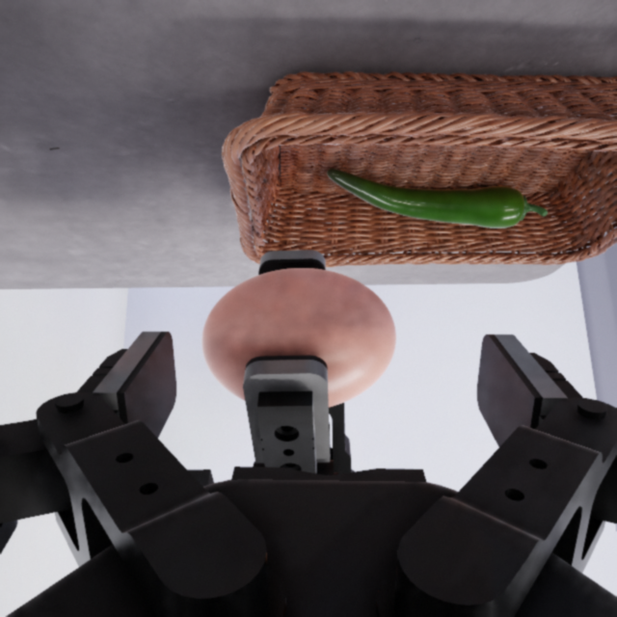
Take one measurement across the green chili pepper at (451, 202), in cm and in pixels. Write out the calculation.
Actual span ≈ 15.5 cm
Opposite edges: (349, 192), (547, 212)
Span in pixels = sqrt((547 - 349)^2 + (212 - 192)^2) = 199 px
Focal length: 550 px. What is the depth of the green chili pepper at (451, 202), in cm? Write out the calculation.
Distance = focal length * actual span / span in pixels = 550 * 15.5 / 199 = 42.8 cm
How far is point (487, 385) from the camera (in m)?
0.143
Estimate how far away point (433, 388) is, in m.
1.390
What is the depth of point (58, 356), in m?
1.044
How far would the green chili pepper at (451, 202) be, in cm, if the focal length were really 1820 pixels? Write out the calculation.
Distance = focal length * actual span / span in pixels = 1820 * 15.5 / 199 = 141.8 cm
